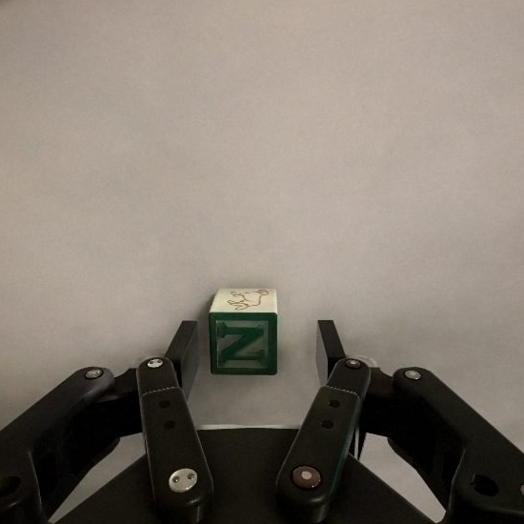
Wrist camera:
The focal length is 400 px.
1. Is the point at (44, 20) on the gripper's right or left side? Reply in plain English.
It's left for the point at (44, 20).
2. Is the point at (501, 147) on the gripper's right or left side? Reply in plain English.
It's right for the point at (501, 147).
3. If I want the fingers aimed exactly at the point at (241, 46), how do I shift them without going forward? Reply in plain English.
Needs 7 mm to the left and 128 mm up to point at the point at (241, 46).
